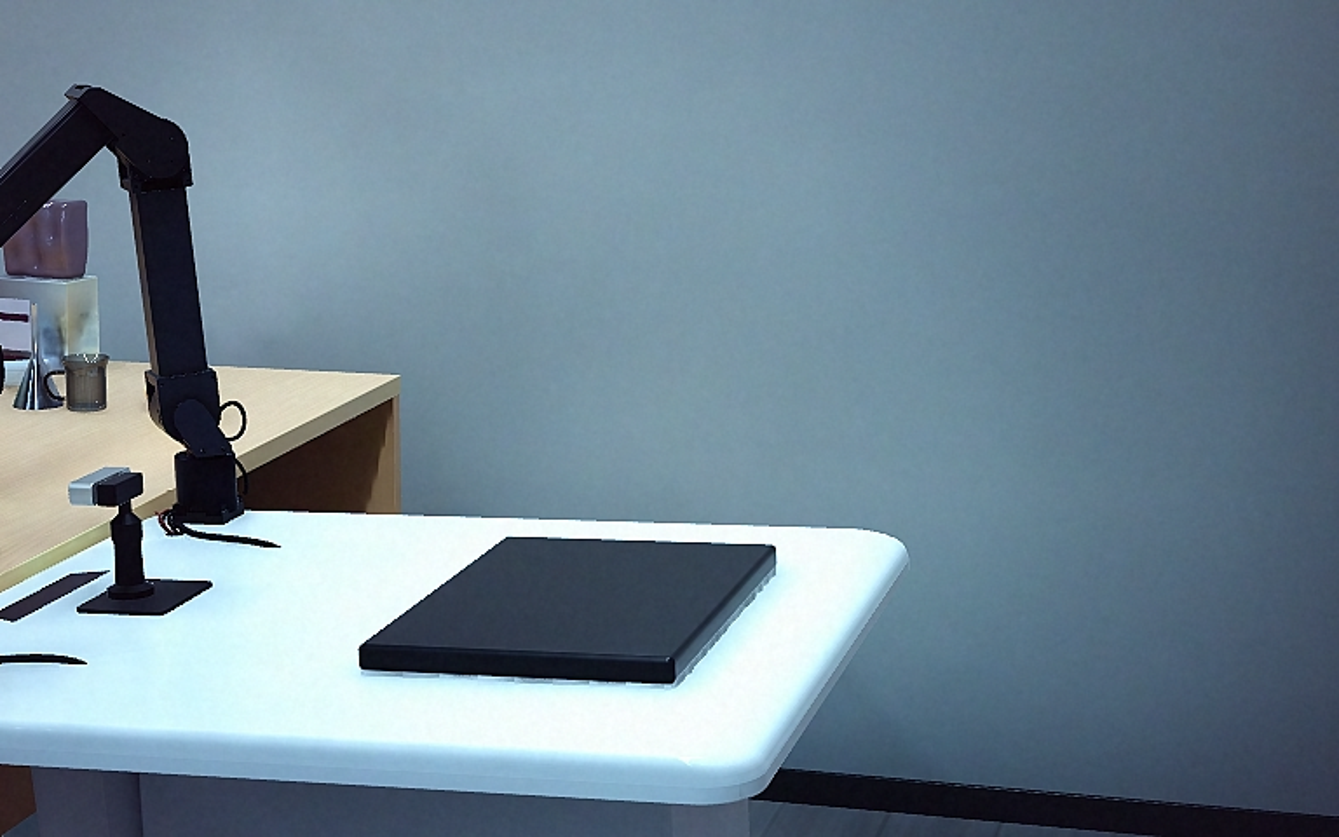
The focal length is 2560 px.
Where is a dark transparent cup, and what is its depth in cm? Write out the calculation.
Position in the image: (79, 393)
Edge pixels: (44, 383), (106, 383)
Span in the image = 106 - 44 = 62 px
Real span ≈ 7.6 cm
Depth = focal length × real span / span in the image = 2560 × 7.6 / 62 = 313.8 cm
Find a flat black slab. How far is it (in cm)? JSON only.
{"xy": [656, 588], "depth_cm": 217.3}
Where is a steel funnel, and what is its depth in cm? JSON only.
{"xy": [35, 368], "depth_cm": 315.6}
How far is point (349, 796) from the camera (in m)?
2.108
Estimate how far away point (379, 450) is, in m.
3.398
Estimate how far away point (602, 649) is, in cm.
199.2
